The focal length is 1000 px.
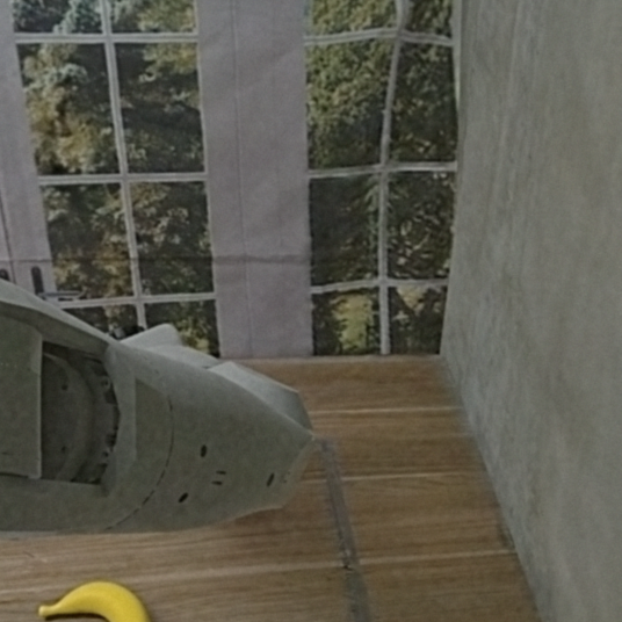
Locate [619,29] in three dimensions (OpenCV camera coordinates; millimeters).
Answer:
(301, -276, 951)

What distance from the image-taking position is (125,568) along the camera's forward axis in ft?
4.068

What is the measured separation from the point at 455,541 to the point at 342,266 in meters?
0.549

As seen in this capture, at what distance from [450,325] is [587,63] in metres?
0.705

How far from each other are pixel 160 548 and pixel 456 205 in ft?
2.424

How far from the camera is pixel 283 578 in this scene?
1.221 metres

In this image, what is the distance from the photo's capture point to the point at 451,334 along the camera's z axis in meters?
1.668

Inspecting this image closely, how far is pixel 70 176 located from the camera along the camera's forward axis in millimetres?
1542

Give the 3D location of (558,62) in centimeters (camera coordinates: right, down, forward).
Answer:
(28.7, -28.8, 113.4)

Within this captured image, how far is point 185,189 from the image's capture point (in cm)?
156.6

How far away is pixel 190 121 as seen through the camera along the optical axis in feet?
4.995

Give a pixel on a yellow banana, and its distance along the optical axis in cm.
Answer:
[132,619], 111.5 cm

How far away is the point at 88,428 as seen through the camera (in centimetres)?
53.8

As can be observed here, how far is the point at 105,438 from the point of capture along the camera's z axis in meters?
0.539

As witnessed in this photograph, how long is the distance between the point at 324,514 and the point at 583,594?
16.31 inches
